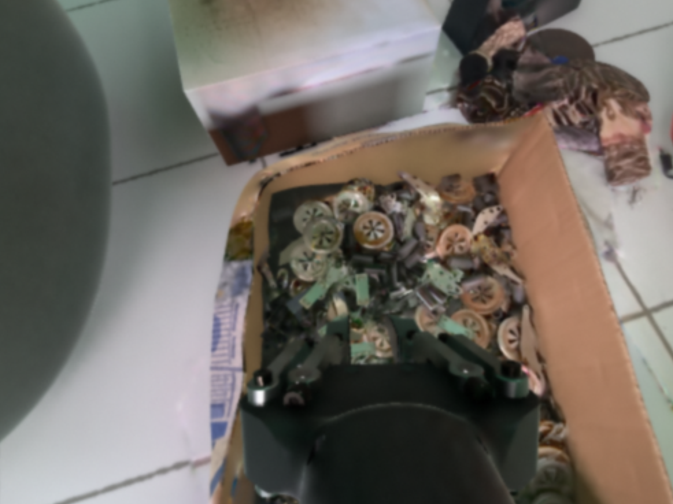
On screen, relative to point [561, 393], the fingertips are higher.
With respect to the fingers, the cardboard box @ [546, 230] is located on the right.
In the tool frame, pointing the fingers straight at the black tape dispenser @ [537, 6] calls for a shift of 21.0 cm to the right and 29.2 cm up.
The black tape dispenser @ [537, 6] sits 44.7 cm from the gripper's fingertips.
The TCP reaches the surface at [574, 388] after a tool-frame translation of 15.6 cm to the right, 6.7 cm down and 4.4 cm forward.
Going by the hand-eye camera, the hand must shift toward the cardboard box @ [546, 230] up.
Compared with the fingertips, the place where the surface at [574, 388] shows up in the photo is lower.
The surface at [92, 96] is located 32.9 cm from the end effector's fingertips.
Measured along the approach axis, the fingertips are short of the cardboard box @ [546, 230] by 8.5 cm.
